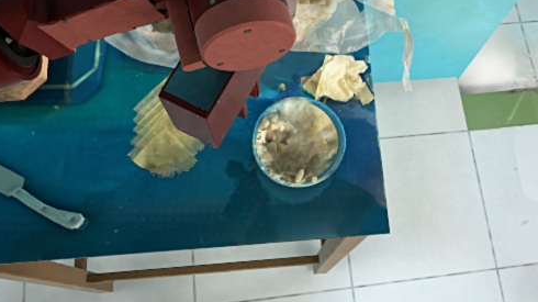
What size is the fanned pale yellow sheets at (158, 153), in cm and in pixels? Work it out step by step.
Actual size ≈ 5.8 cm
Edge pixels: (148, 143), (178, 173)
Apparent size = √((178 - 148)² + (173 - 143)²) = 42 px
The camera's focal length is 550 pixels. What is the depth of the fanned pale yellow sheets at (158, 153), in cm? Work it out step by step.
Depth = focal length × actual size / apparent size = 550 × 5.8 / 42 = 76.0 cm
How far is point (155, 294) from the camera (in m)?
1.379
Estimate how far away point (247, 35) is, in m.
0.289
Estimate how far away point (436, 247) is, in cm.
150.1
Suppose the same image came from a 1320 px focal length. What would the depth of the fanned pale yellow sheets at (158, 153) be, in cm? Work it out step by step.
Depth = focal length × actual size / apparent size = 1320 × 5.8 / 42 = 182.3 cm
